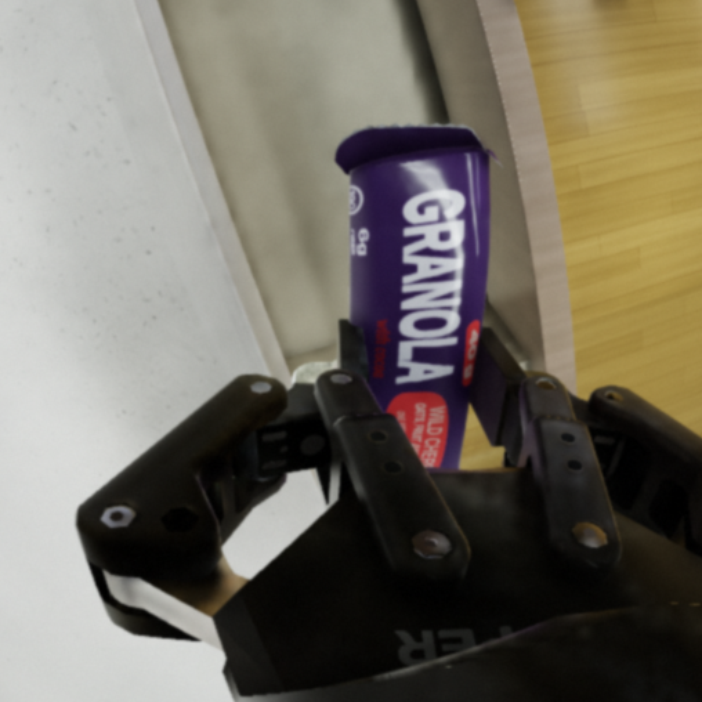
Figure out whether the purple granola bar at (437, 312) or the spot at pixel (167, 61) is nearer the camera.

the purple granola bar at (437, 312)

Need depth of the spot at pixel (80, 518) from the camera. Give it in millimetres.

73 mm

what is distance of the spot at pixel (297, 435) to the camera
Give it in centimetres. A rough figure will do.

12 cm

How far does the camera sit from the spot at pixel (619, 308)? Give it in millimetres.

1196 mm

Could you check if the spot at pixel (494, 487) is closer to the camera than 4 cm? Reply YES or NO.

NO

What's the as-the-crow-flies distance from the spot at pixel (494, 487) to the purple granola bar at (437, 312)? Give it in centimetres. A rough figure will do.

7 cm

